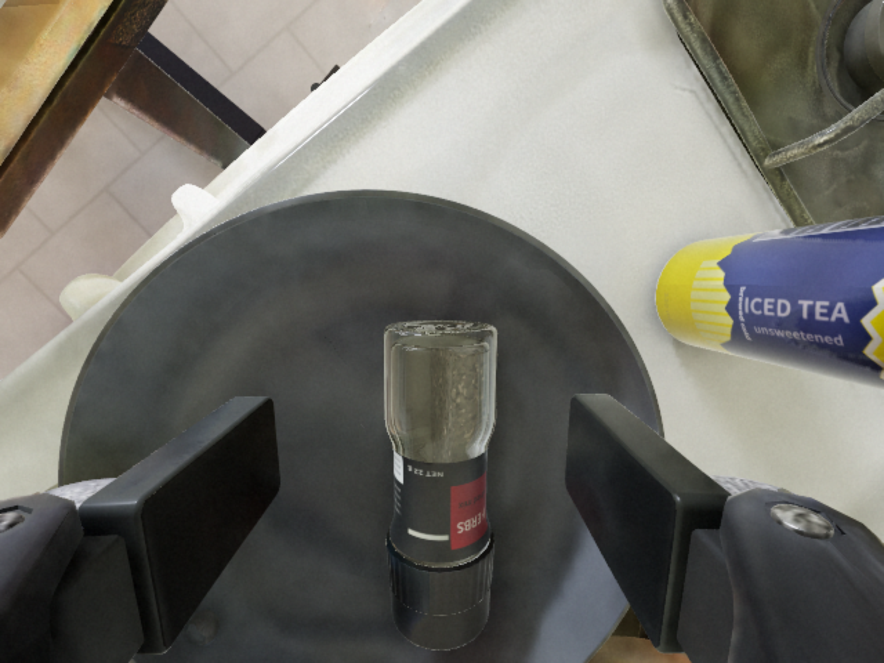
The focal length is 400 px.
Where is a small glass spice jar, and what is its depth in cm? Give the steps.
Location: (439, 495)
Opposite edges: (440, 320), (440, 567)
Size in the image = 567 − 320 = 247 px
Real size ≈ 9.1 cm
Depth = focal length × real size ÷ size in the image = 400 × 9.1 ÷ 247 = 14.7 cm
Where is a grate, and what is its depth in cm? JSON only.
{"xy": [763, 160], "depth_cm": 21.3}
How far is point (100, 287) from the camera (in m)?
0.26
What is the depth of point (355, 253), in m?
0.16
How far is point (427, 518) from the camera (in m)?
0.15
